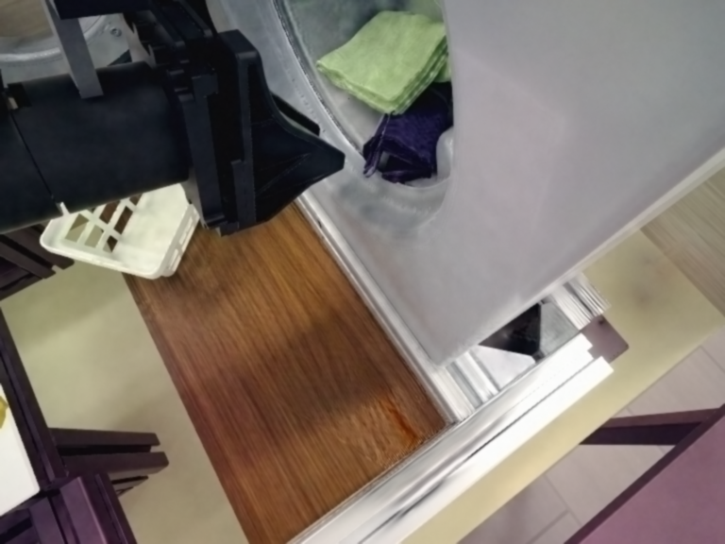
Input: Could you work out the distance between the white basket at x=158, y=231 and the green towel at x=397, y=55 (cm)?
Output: 27.2cm
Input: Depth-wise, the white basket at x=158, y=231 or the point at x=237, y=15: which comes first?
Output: The point at x=237, y=15
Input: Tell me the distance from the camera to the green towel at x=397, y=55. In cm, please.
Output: 30.2cm
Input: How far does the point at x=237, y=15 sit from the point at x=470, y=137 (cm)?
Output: 27.3cm
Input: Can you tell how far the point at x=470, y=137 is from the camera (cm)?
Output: 14.8cm
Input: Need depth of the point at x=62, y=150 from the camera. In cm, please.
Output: 17.5cm
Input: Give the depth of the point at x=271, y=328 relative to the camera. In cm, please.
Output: 39.3cm
